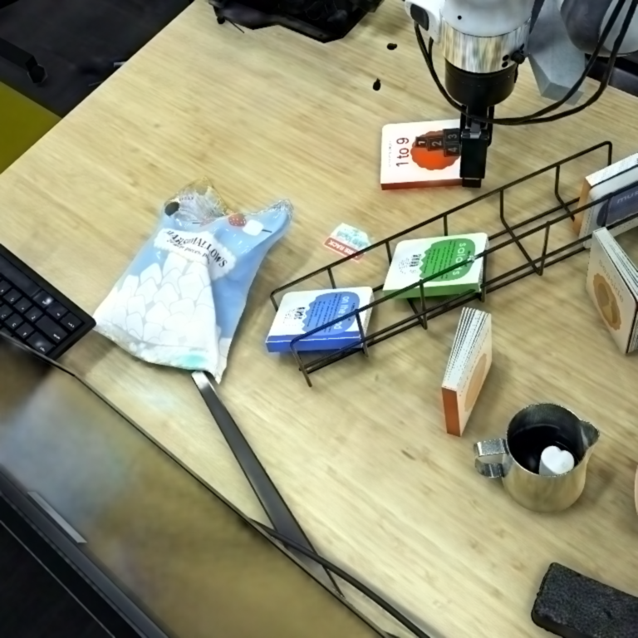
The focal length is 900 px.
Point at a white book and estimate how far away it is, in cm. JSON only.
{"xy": [620, 303], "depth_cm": 84.0}
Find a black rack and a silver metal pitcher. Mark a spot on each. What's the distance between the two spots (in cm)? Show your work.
Black rack: pixel (609, 197), depth ≈ 85.5 cm
Silver metal pitcher: pixel (524, 449), depth ≈ 85.4 cm
Offset across the image ≈ 25.3 cm
Depth offset = 85.5 - 85.4 = 0.1 cm
Straight-line distance = √(offset across the image² + depth offset²) = √(25.3² + 0.1²) = 25.3 cm
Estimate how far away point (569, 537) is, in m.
0.806
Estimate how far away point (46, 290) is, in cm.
97.7
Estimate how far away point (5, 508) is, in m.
0.478
